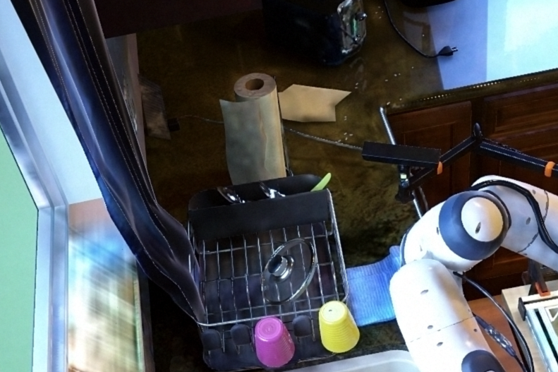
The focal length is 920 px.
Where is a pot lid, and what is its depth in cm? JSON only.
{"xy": [287, 277], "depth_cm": 188.2}
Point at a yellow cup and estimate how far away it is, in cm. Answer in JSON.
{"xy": [333, 339], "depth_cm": 177.4}
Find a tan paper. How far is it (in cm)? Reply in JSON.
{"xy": [305, 98], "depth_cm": 243.1}
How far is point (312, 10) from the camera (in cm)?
243.9
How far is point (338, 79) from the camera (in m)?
2.493
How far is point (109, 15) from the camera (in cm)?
180.6
